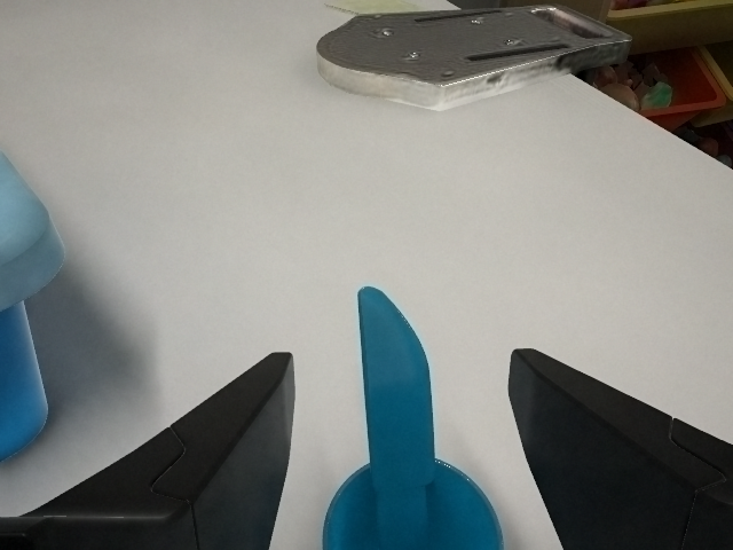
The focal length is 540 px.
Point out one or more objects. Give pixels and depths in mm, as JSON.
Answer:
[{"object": "blue knife", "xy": [399, 418], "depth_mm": 133}, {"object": "grey metal mounting plate", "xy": [482, 57], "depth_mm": 449}]

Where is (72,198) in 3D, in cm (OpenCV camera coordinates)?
(-17.8, -4.6, 33.0)

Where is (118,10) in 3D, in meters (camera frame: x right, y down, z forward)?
(-0.287, -0.305, 0.628)

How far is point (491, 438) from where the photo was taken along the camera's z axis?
204 millimetres

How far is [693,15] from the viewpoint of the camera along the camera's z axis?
972 millimetres

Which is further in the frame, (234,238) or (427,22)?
(427,22)

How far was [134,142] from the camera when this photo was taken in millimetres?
384

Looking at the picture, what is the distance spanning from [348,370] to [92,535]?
0.19 metres

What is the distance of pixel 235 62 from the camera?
501 mm

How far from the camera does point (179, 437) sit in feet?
0.23

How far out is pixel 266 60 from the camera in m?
0.51

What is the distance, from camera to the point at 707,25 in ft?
3.33

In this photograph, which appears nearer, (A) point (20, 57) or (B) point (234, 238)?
(B) point (234, 238)

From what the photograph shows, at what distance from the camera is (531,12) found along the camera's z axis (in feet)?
1.80

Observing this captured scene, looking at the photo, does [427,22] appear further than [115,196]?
Yes

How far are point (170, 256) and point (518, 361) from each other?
22.9 centimetres

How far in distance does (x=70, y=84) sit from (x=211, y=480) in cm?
50.3

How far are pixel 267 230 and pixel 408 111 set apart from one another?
17.7cm
